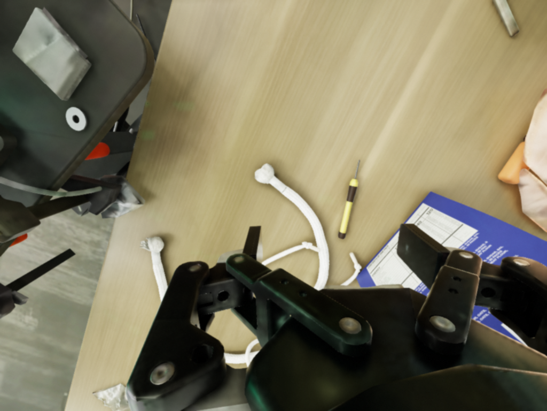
Tell me the distance from the viewpoint to the white string located at (312, 248). I need it in cm. Use a full sentence.
Looking through the camera, the white string located at (312, 248) is about 35.0 centimetres away.

what depth is the thick white rope located at (268, 173) at
I need it in cm. Use a full sentence.
The distance from the camera to the thick white rope located at (268, 173) is 31.6 centimetres.

Between the thick white rope located at (268, 173) and the metal rod located at (513, 26), what's the distance? I need it in cm. Use a full sentence.
A string stretched from the thick white rope located at (268, 173) to the metal rod located at (513, 26) would measure 32.0 centimetres.

I'd like to know which is nearer the camera: the metal rod located at (513, 26) or the washer located at (69, 112). Use a full sentence.
The nearer to the camera, of the metal rod located at (513, 26) and the washer located at (69, 112), is the washer.

is the spot at pixel (354, 358) behind the spot at pixel (471, 205) depth-wise
No

When you look at this picture and think about how far things are from the camera, which would you say is nearer, the small yellow screwdriver located at (352, 182) or the spot at pixel (94, 220)? Use a full sentence.
Of the small yellow screwdriver located at (352, 182) and the spot at pixel (94, 220), the lower depth value goes to the small yellow screwdriver located at (352, 182).

